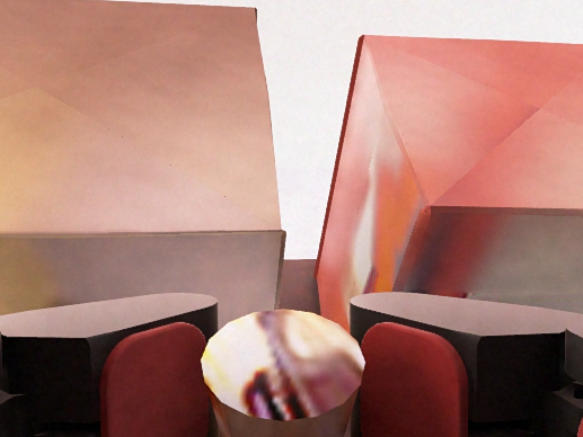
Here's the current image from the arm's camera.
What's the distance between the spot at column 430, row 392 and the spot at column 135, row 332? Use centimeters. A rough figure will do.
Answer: 6cm
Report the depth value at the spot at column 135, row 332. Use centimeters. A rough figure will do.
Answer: 12cm
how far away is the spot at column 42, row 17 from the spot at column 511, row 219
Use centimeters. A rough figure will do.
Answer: 27cm
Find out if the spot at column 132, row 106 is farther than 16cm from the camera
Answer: Yes
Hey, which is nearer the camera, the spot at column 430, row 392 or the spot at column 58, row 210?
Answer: The spot at column 430, row 392
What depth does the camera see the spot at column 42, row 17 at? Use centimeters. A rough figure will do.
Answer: 32cm
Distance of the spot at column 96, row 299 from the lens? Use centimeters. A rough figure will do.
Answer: 24cm
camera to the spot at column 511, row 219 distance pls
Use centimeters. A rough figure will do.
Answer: 27cm
